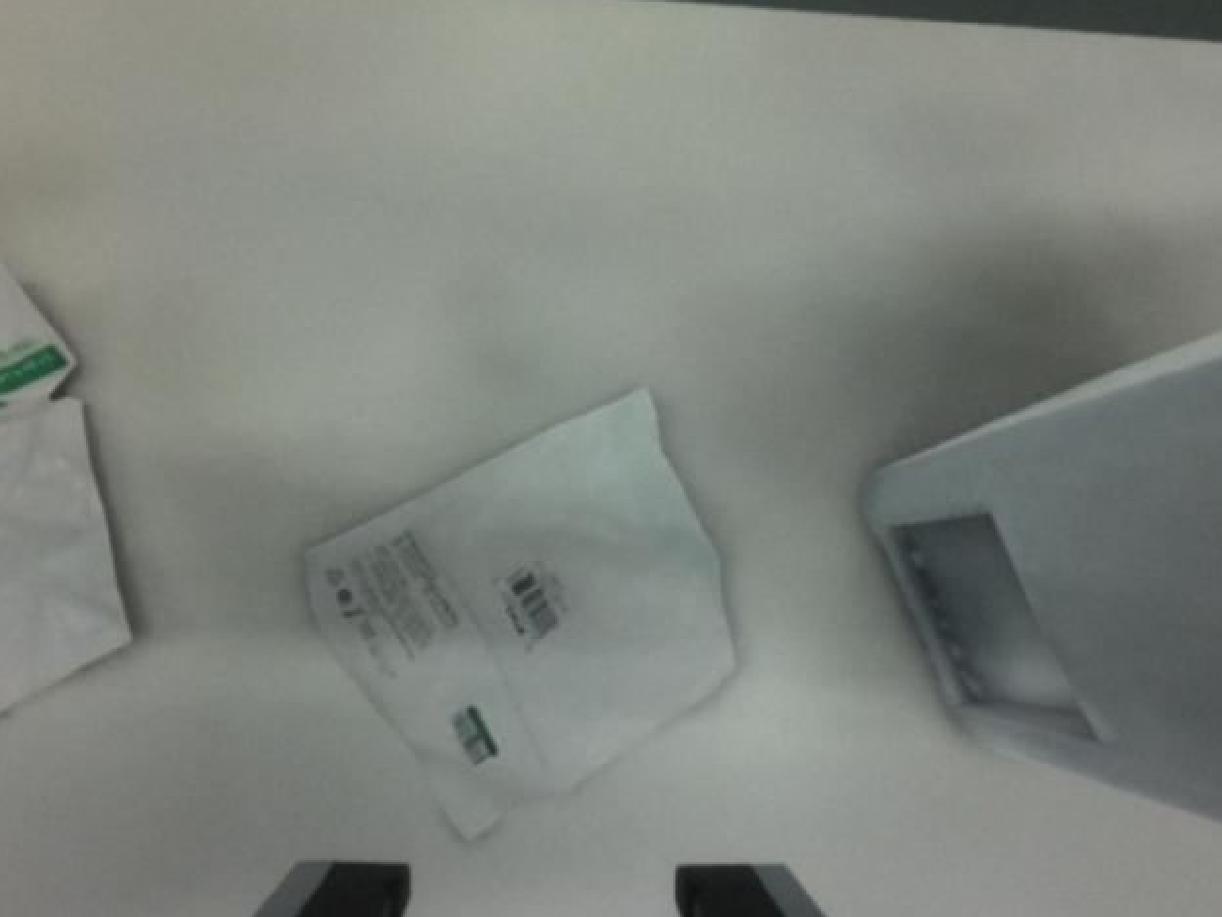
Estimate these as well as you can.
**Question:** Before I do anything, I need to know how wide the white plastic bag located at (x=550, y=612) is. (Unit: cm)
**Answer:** 18.4

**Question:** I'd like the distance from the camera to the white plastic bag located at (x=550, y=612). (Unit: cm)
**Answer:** 27.6

